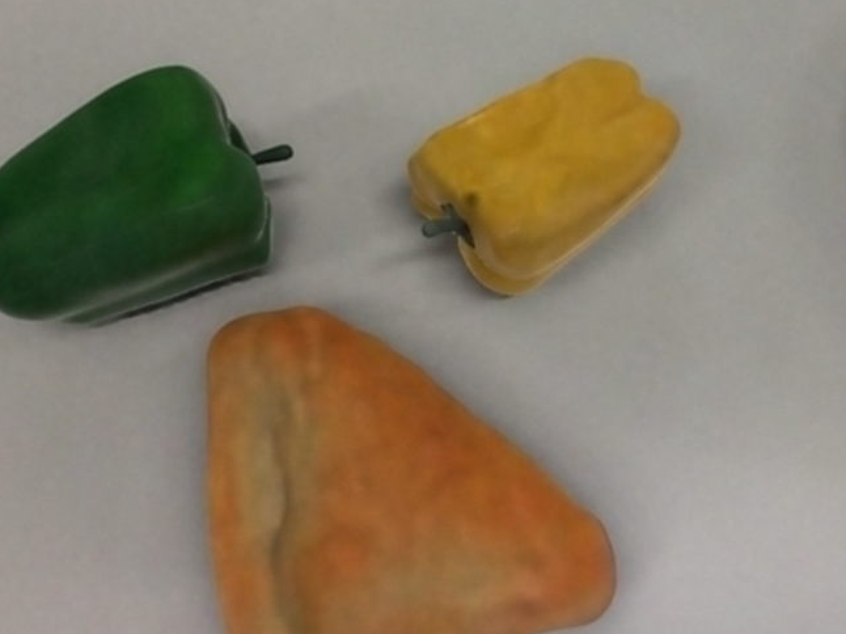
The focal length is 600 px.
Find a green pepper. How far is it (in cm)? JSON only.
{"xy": [165, 224], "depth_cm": 17.0}
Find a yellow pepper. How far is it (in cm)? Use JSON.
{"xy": [536, 165], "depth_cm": 18.2}
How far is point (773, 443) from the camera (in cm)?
20.2
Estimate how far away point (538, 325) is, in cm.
21.9
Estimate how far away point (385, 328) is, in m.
0.221
